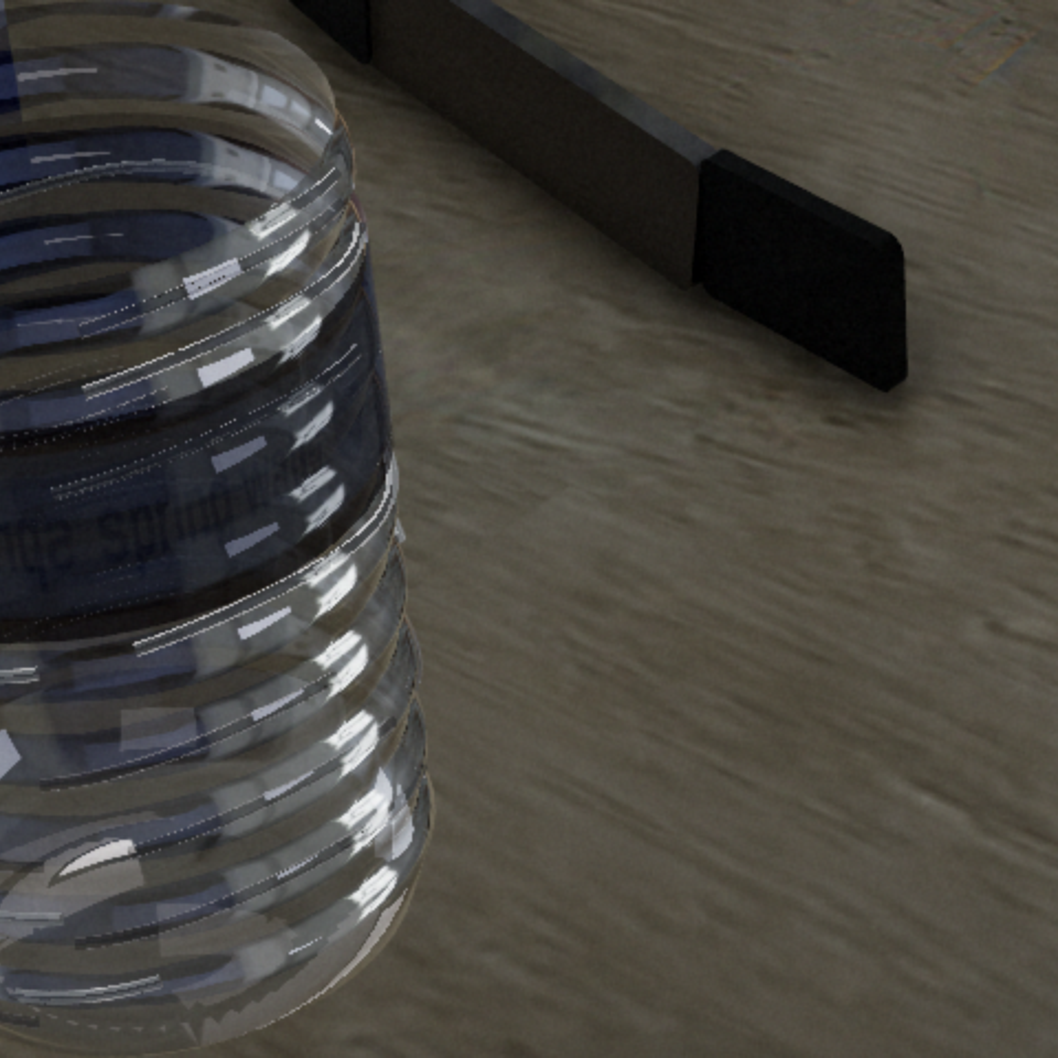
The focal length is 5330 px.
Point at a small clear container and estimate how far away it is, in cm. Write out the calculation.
Location: (80, 613)
Edges: (0, 11), (203, 1046)
Span in the image = √((203 − 0)² + (1046 − 11)²) = 1055 px
Actual span ≈ 9.9 cm
Depth = focal length × actual span / span in the image = 5330 × 9.9 / 1055 = 50.0 cm
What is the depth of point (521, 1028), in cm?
50.7
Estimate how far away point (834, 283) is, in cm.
59.4
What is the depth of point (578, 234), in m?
0.637
